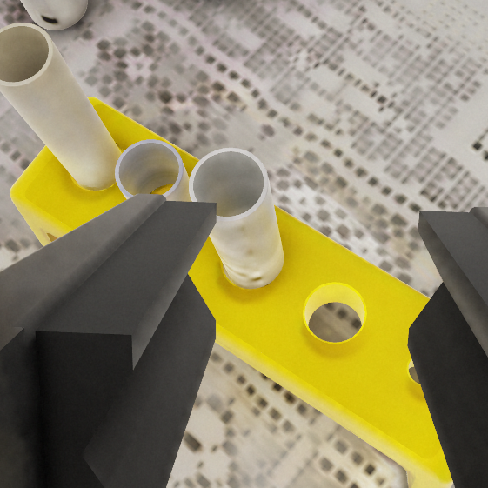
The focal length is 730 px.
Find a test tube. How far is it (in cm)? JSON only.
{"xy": [32, 95], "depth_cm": 16.1}
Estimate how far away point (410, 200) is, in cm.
25.5
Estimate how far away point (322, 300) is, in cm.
20.7
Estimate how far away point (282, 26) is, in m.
0.279
